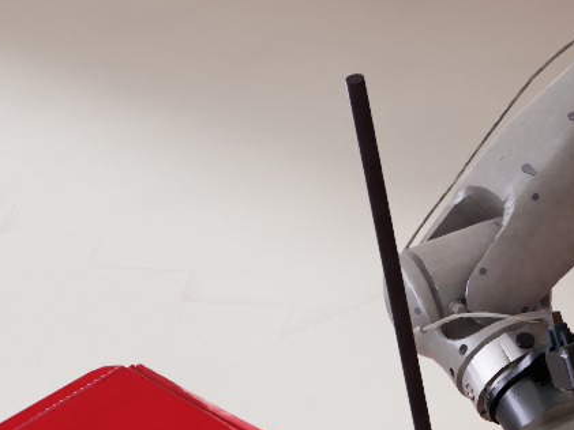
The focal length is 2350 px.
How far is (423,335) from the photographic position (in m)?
1.584

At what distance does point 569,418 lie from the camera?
5.007 feet

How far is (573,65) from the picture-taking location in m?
1.629

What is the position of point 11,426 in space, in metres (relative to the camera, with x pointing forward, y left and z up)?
(2.177, 0.253, -0.195)

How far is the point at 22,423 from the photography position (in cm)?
217.9

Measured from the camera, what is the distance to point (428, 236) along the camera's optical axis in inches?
65.02

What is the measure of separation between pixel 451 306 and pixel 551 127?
0.140m

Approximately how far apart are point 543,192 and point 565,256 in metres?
0.048

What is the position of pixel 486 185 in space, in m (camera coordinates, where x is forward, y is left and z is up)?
(1.614, -0.137, 0.020)

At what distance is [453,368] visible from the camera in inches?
61.74

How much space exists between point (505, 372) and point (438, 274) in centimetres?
8.6

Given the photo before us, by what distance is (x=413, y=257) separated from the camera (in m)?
1.602

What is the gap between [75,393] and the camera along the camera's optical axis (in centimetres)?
221.2

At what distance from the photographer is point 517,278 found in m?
1.570

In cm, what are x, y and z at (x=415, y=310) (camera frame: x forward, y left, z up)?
(157.9, -8.6, -6.5)
